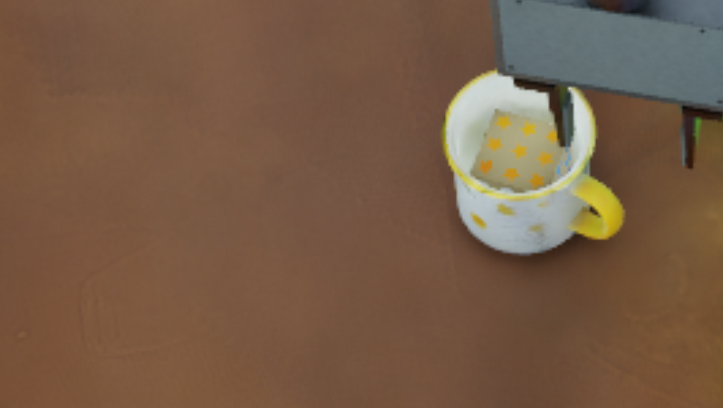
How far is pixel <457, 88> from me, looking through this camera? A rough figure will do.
2.6 meters
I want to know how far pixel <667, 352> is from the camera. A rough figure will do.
2.5 meters
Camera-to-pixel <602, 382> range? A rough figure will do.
2.5 meters
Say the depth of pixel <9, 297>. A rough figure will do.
2.6 meters
